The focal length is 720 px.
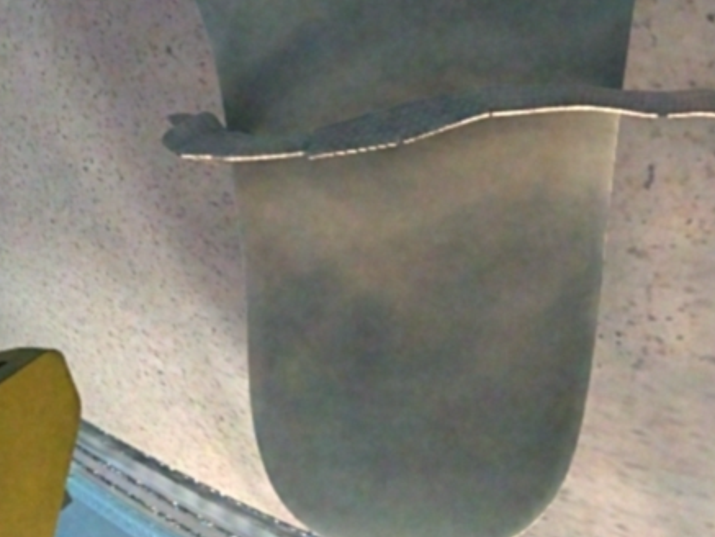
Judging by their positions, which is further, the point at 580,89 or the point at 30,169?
the point at 30,169

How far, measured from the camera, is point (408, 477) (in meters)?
0.168

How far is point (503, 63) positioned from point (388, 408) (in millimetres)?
80

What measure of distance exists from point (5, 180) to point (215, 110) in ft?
0.743

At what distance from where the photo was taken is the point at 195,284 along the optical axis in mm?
347

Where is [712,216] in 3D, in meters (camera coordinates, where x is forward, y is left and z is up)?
(0.185, -0.100, 0.013)

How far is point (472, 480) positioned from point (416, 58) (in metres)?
0.099

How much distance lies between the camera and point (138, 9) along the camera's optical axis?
27.5cm

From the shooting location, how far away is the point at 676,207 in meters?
0.190

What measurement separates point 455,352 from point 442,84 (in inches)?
2.29

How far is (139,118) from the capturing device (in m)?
0.309

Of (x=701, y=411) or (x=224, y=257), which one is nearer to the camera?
(x=701, y=411)

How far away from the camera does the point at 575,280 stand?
5.82 inches

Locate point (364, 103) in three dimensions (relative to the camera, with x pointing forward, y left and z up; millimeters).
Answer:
(140, -1, 33)

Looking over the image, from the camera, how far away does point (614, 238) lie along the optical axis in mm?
207

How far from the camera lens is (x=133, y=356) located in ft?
1.410

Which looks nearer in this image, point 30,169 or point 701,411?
point 701,411
